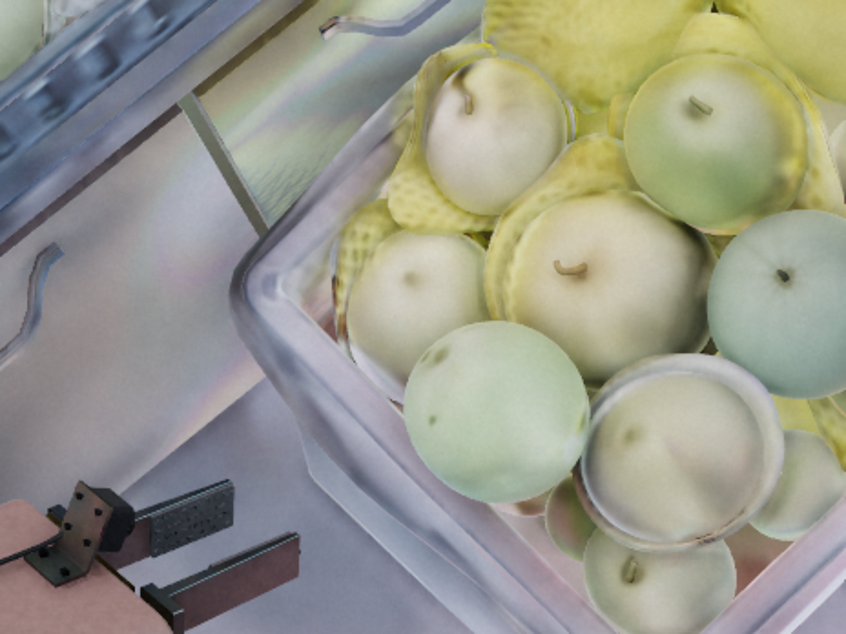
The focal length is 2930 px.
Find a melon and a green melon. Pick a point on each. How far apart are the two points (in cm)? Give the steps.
Melon: pixel (690, 445), depth ≈ 154.1 cm
Green melon: pixel (757, 159), depth ≈ 156.7 cm
Gap in the image plane ≈ 15.7 cm
Depth gap = 156.7 − 154.1 = 2.6 cm
Total distance = √(gap in the image plane² + depth gap²) = √(15.7² + 2.6²) = 15.9 cm
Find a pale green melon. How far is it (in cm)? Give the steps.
Position in the image: (491, 434)
Opposite edges: (432, 346), (563, 477)
Size in the image = √((563 − 432)² + (477 − 346)²) = 185 px
Real size ≈ 9.9 cm
Depth = focal length × real size / size in the image = 2930 × 9.9 / 185 = 156.8 cm
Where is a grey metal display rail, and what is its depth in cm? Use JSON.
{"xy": [108, 37], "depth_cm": 151.5}
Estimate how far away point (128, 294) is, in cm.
186.5
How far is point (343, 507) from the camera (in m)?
2.338
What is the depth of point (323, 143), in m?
1.883
